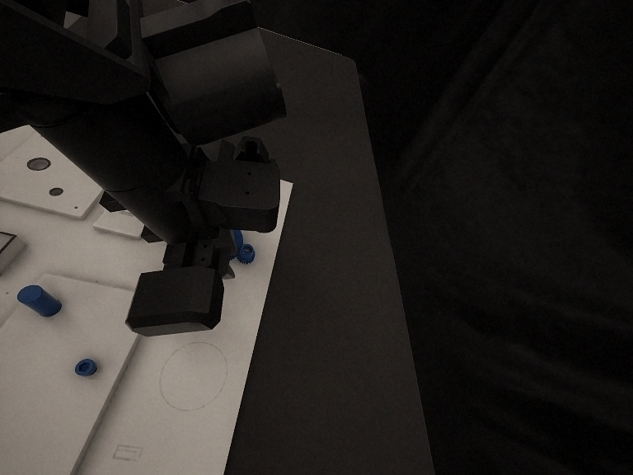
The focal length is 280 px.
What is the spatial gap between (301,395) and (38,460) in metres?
0.21

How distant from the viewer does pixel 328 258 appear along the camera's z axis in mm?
405

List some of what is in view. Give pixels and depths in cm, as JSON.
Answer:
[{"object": "blue peg", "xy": [39, 301], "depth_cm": 23.5}]

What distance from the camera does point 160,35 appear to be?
0.13 meters

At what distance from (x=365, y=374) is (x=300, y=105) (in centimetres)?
52.2

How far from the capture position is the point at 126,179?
0.538 ft

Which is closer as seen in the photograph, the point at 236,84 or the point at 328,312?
the point at 236,84

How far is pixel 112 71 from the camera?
11.1 cm

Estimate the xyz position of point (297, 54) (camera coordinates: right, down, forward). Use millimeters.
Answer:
(-50, -469, 715)

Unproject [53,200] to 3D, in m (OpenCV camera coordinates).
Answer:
(-0.301, -0.042, 0.319)

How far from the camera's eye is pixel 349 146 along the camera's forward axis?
0.57 m

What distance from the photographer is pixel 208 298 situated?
195 mm

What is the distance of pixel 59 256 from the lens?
11.74 inches

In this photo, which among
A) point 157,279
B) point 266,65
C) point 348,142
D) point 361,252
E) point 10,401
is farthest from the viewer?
point 348,142

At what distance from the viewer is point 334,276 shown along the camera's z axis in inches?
15.43

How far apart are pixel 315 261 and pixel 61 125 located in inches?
11.89

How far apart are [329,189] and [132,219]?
291 mm

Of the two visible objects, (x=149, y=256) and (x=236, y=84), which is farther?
(x=149, y=256)
